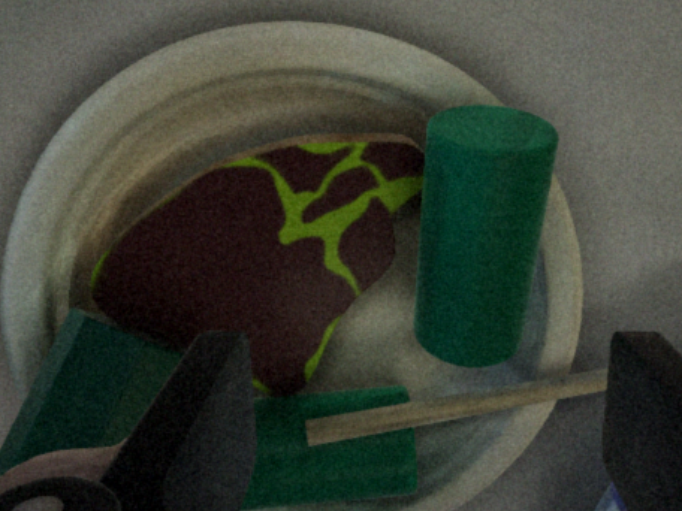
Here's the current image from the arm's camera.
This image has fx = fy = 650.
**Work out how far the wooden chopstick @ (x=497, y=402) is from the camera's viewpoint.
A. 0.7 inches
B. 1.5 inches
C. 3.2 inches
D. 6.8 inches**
D.

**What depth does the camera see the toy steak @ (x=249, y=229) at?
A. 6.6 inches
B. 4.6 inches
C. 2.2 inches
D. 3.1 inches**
A.

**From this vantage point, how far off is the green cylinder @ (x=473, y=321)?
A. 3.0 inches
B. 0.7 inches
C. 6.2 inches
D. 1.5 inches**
C.

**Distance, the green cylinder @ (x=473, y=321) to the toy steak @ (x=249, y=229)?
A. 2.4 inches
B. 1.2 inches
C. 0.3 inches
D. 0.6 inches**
A.

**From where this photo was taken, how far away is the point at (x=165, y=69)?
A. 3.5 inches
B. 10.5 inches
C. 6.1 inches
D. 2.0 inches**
C.

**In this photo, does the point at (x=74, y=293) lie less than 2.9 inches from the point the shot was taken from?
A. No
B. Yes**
A.

